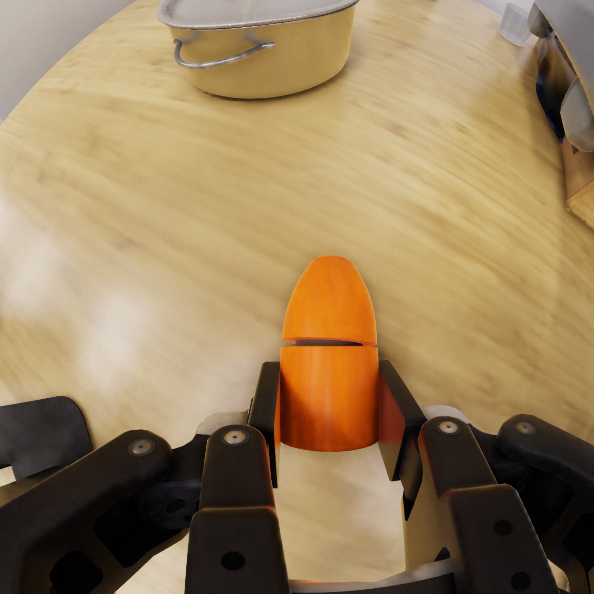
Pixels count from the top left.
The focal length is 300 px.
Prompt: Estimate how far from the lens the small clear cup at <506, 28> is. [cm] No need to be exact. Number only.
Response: 17

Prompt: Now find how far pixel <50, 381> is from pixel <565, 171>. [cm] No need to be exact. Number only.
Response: 35

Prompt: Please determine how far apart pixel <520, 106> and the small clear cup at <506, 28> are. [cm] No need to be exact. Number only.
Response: 14

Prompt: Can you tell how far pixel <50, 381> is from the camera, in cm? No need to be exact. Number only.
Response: 12

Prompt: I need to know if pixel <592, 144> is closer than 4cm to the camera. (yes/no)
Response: No

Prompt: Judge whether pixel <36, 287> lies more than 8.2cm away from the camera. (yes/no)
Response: Yes

